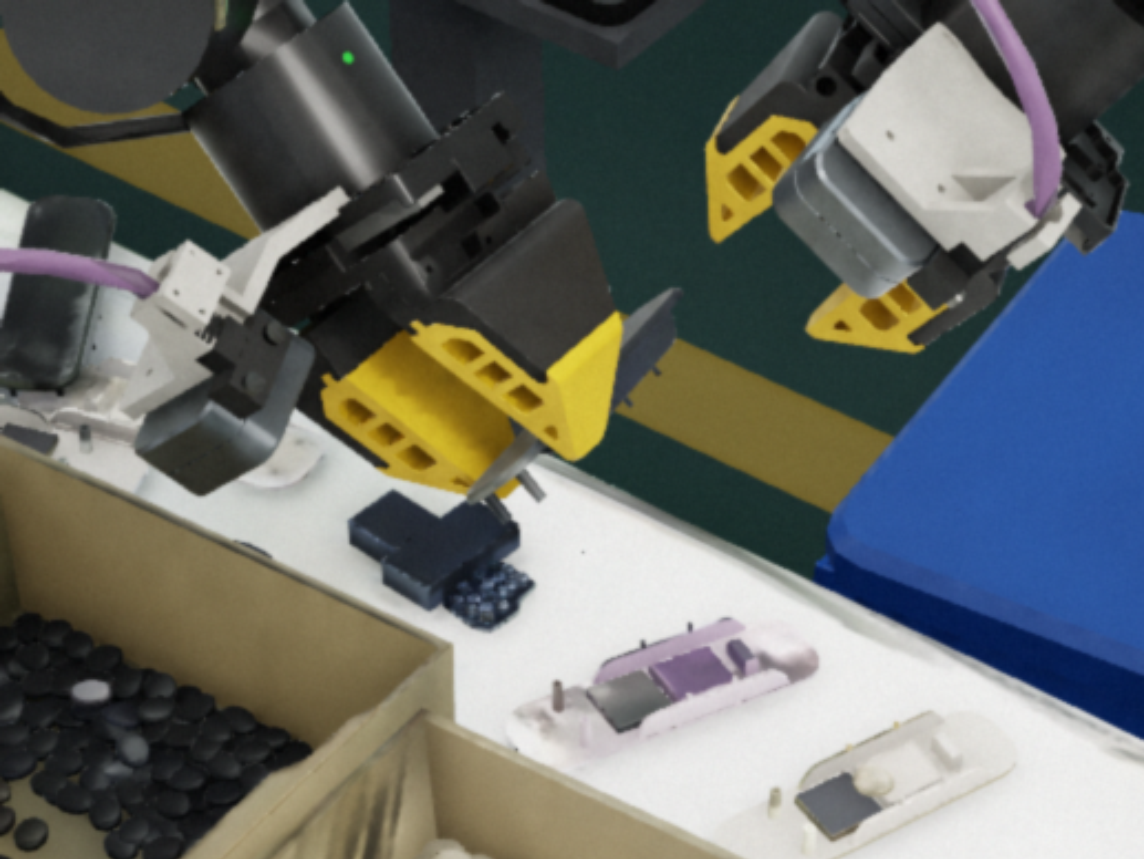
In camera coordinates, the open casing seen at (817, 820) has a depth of 1.31 meters.
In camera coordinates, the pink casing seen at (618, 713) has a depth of 1.34 meters.
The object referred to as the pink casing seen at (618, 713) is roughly 0.10 meters long.
